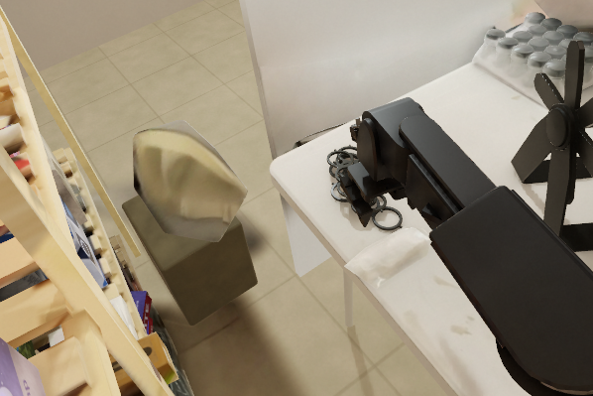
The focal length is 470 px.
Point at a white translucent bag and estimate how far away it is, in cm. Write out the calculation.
Location: (405, 246)
Endpoints: (379, 240), (400, 271)
Apparent size = √((400 − 379)² + (271 − 240)²) = 37 px
Physical size ≈ 6.9 cm
Distance from the camera = focal length × physical size / apparent size = 470 × 6.9 / 37 = 87.6 cm
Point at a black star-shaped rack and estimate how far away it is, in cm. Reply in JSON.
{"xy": [560, 133], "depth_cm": 71.3}
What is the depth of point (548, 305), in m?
0.350
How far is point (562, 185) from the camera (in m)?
0.739
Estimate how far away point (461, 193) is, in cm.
45.7
